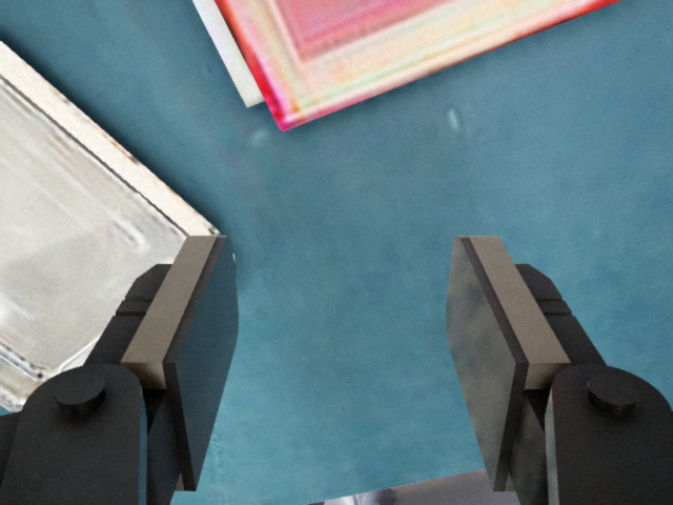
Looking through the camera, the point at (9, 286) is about 33 cm away.
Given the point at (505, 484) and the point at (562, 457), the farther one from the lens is the point at (505, 484).
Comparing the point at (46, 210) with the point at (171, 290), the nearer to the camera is the point at (171, 290).
